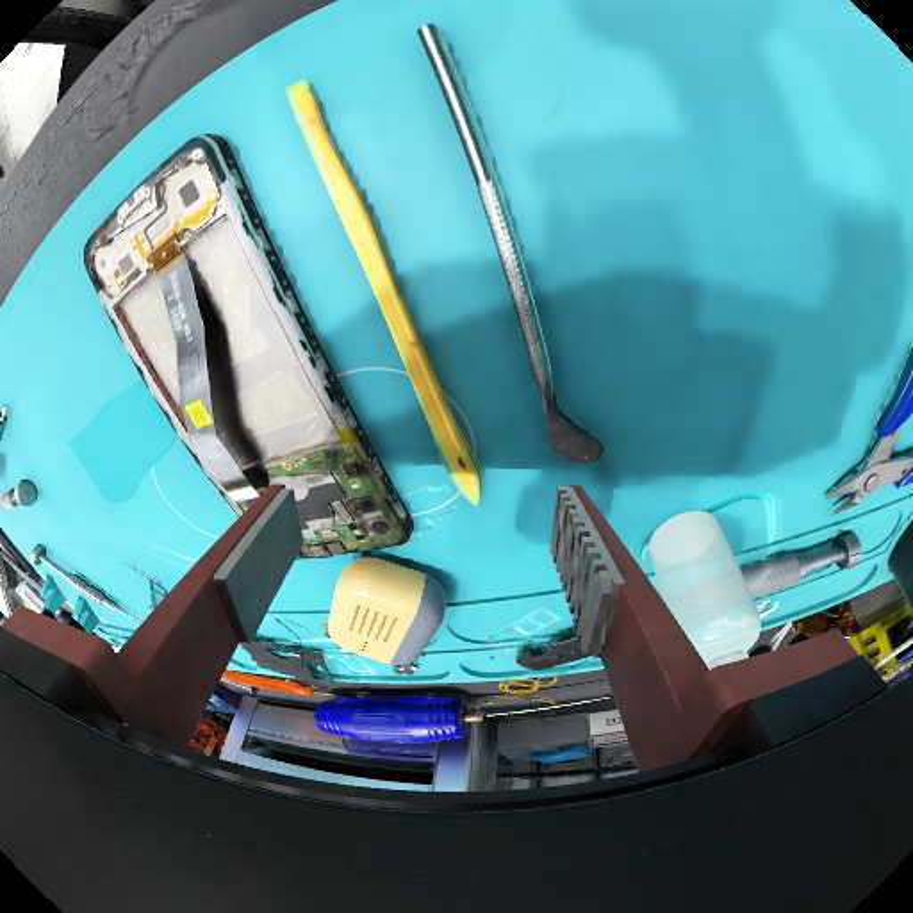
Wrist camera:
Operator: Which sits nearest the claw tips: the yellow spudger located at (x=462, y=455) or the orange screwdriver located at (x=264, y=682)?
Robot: yellow spudger
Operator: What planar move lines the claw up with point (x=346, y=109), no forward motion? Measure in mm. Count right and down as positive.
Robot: (-19, -109)
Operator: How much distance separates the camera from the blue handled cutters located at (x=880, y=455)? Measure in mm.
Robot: 110
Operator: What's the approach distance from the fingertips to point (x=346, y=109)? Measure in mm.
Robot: 9
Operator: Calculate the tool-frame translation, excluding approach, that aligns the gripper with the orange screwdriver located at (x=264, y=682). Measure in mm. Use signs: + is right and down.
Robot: (-153, 229)
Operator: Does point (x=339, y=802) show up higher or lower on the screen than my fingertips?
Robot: lower
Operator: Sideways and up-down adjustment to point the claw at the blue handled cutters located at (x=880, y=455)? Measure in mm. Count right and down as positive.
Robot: (188, -15)
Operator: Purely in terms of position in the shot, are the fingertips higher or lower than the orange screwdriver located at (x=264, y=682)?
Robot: higher
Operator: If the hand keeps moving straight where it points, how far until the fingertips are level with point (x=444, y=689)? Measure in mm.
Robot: 88
